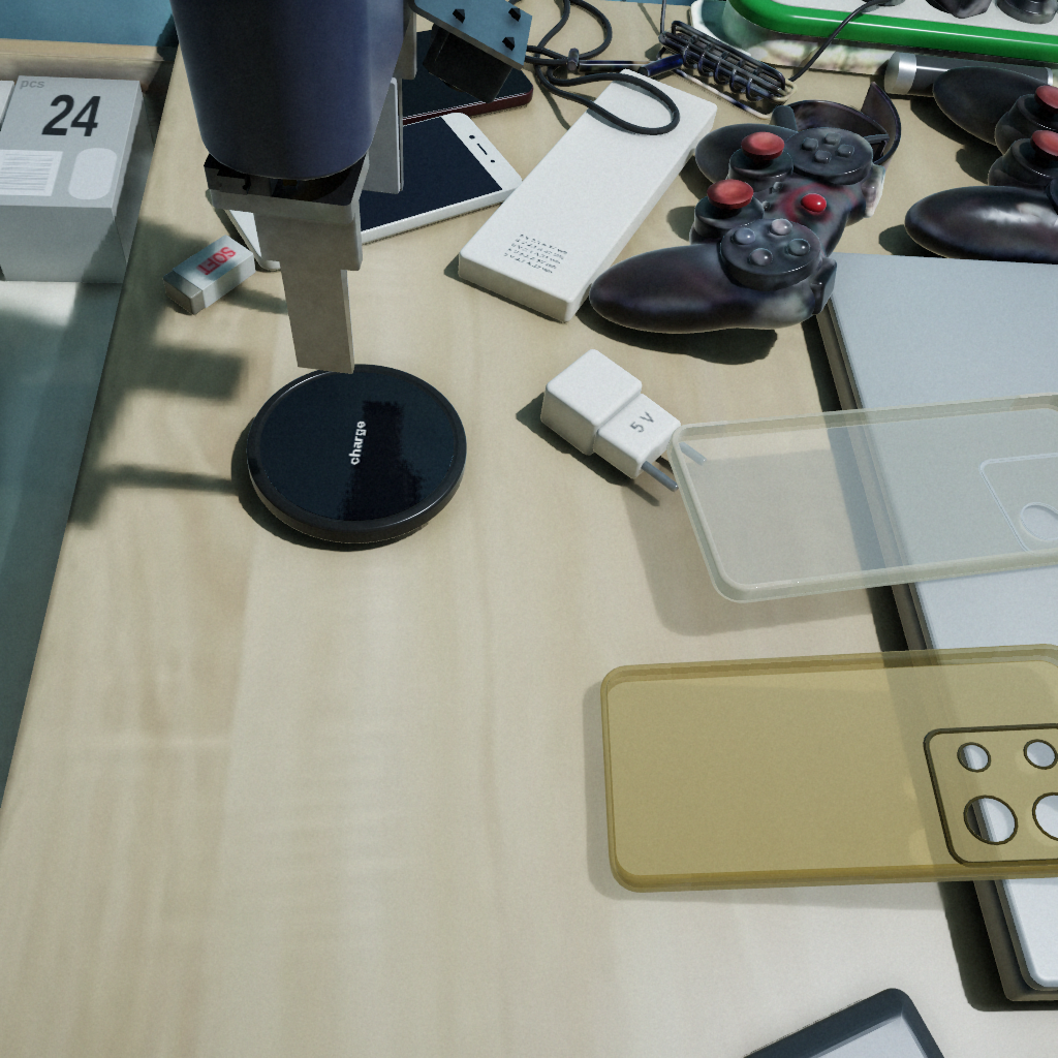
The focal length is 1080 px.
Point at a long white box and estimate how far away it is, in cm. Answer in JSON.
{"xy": [507, 259], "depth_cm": 50.7}
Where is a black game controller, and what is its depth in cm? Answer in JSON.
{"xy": [751, 277], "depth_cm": 46.5}
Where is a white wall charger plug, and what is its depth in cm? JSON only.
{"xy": [590, 424], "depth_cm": 44.6}
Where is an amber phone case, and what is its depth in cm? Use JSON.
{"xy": [850, 813], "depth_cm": 36.2}
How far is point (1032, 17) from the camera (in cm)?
63.8
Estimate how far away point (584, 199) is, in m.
0.538
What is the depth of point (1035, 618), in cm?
40.8
